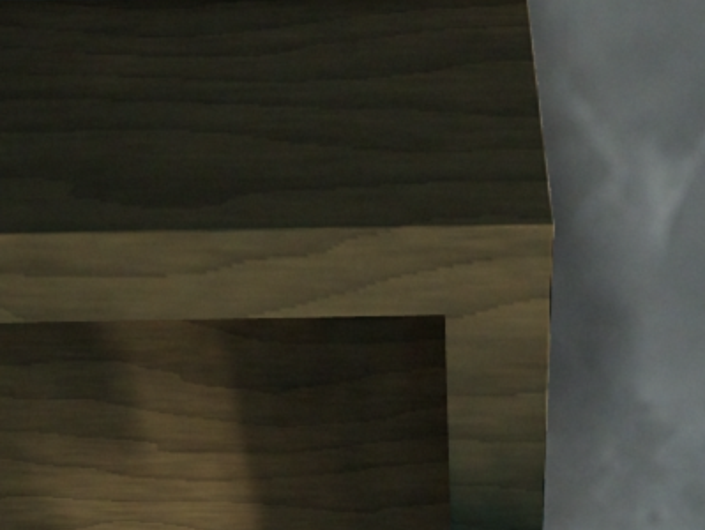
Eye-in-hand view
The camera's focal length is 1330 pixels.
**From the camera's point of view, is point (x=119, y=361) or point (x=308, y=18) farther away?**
Comparing point (x=119, y=361) and point (x=308, y=18), the more distant object is point (x=119, y=361).

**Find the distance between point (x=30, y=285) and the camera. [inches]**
In this image, the depth of point (x=30, y=285) is roughly 3.9 inches.

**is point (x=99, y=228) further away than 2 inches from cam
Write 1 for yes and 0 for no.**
1

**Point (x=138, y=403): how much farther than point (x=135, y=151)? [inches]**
Point (x=138, y=403) is farther from the camera than point (x=135, y=151) by 1.9 inches.

